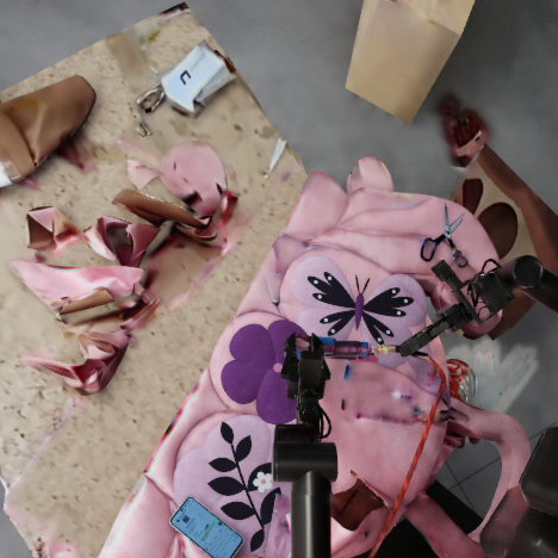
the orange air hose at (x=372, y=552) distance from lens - 1.60 metres
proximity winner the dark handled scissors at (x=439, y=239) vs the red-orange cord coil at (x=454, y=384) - the dark handled scissors
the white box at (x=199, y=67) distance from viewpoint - 2.07 metres
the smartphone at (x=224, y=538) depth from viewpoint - 1.55 metres
